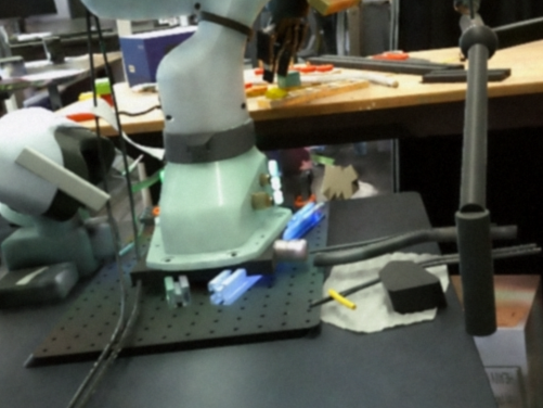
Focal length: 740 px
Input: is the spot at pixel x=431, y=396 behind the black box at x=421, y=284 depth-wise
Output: No.
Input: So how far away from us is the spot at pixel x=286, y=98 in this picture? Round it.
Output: 133 centimeters.
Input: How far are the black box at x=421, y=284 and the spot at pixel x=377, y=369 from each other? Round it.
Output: 12 centimeters.
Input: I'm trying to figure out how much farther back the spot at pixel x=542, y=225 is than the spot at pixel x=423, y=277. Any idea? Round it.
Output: 123 centimeters.
